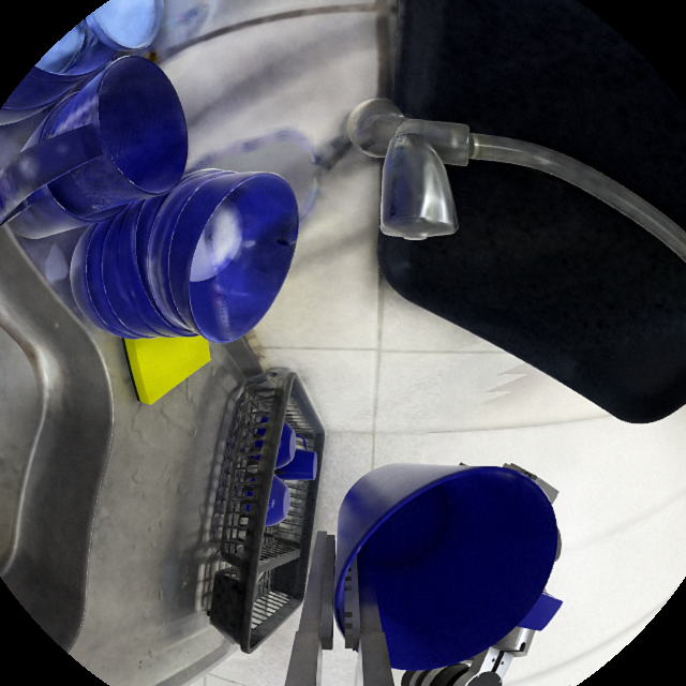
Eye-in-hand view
**Question:** nearer the camera? the tap at (384, 117) or the black dish rack at (288, 573)
**Answer:** tap

**Question:** How far off is the blue mug at (443, 568) from whoever took this picture, in centimeters?
**Answer:** 11.0

**Question:** Q: distance between the black dish rack at (288, 573) and the tap at (384, 117), in centimeters?
**Answer:** 75.5

**Question:** Work out how far the spot at (394, 621) is from the camera's viewpoint. (in centimeters)
**Answer:** 7.6

